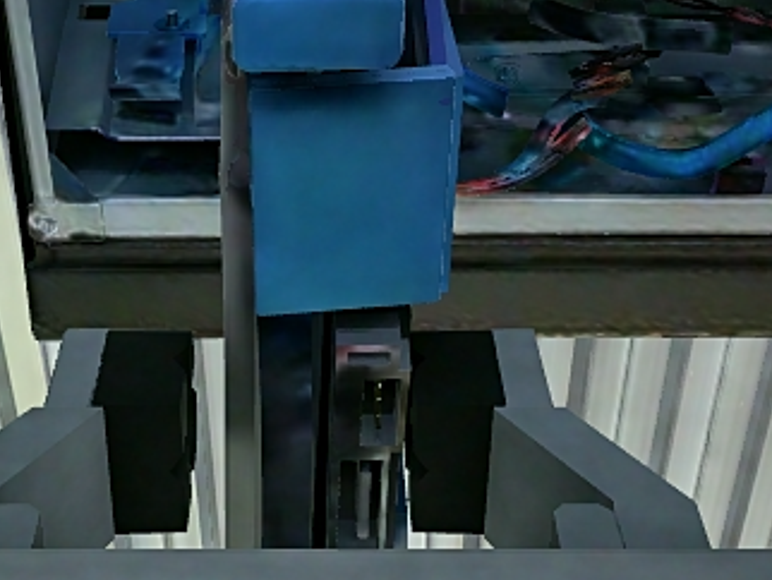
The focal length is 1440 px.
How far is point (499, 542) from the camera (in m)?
0.158
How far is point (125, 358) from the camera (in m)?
0.160
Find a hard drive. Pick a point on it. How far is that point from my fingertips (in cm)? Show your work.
Where the fingertips would meet: pixel (300, 370), depth ~ 17.3 cm
Hard drive: pixel (296, 343), depth ~ 15.4 cm
Forward = object depth - fingertip depth = 15.4 - 17.3 = -1.9 cm
Right of the fingertips ~ 0.0 cm
Down from the fingertips ~ -0.5 cm
Straight-line distance = sqrt(forward**2 + right**2 + down**2) = sqrt((-1.9)**2 + 0.0**2 + (-0.5)**2) = 2.0 cm
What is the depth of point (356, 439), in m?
0.162
